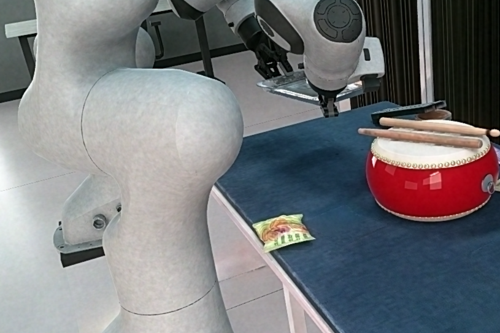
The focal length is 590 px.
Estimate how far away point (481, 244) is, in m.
0.941
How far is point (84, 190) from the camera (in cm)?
107.1
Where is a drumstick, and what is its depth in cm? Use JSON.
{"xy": [469, 141], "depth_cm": 98.4}
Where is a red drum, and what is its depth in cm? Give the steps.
Pixel: (428, 167)
Endpoints: (366, 170), (496, 182)
Size in the image = sqrt((496 - 366)^2 + (182 - 170)^2) = 131 px
Actual size: about 22.6 cm
Distance from the camera = focal length * actual size / size in the image = 590 * 22.6 / 131 = 101.8 cm
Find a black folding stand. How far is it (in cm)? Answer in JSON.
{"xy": [410, 108], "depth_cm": 135.3}
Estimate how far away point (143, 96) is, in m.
0.514
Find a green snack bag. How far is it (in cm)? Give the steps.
Pixel: (283, 233)
Endpoints: (260, 237), (304, 225)
Size in the image = sqrt((304 - 260)^2 + (237 - 225)^2) = 46 px
Actual size: about 7.9 cm
Distance from the camera = focal length * actual size / size in the image = 590 * 7.9 / 46 = 101.3 cm
